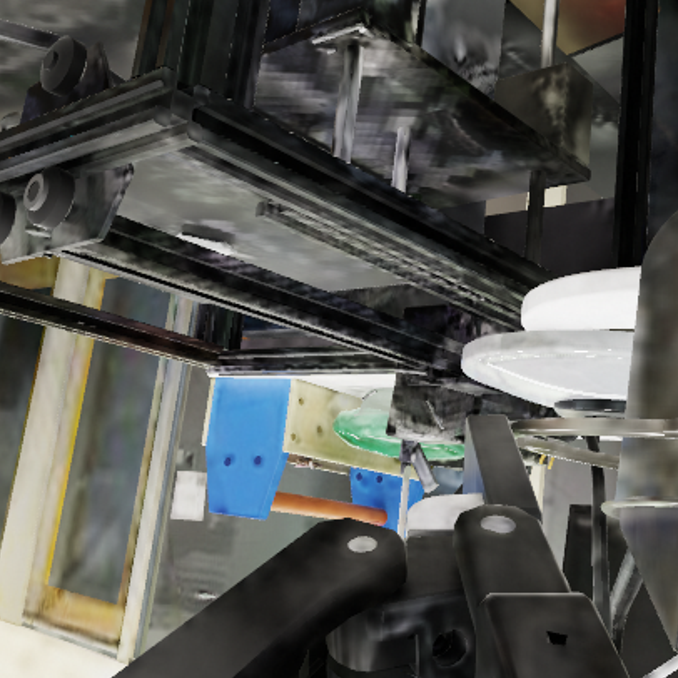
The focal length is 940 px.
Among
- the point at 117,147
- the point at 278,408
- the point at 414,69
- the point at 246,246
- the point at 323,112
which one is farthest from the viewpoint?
the point at 278,408

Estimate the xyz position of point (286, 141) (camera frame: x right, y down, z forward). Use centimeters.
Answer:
(-1.9, -7.3, 34.2)

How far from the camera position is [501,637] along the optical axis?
0.318 feet

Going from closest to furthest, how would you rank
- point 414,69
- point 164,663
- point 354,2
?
point 164,663 → point 354,2 → point 414,69

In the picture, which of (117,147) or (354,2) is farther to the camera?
(354,2)

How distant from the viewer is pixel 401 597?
12.0 cm

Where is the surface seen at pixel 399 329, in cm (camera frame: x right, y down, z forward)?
(3.5, -0.5, 53.4)

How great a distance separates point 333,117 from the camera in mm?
493

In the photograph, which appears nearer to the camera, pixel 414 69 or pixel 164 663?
pixel 164 663

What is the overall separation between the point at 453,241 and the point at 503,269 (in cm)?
4.2

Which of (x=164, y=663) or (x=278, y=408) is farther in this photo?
(x=278, y=408)

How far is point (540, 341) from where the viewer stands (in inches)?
13.52

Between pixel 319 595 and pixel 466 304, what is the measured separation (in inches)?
15.01

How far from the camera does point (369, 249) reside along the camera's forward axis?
40.7 cm

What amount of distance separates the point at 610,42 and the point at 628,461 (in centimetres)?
106.5

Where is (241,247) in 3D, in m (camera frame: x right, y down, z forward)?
(-0.060, -0.056, 0.568)

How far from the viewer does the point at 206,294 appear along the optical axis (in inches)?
17.63

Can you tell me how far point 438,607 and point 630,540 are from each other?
58 millimetres

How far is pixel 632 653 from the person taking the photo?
89.7 cm

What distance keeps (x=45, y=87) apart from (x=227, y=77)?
92 mm

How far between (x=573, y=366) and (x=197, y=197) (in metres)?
0.23

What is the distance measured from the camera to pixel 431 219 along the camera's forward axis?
1.333 ft

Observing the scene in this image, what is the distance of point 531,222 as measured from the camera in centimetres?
52.3
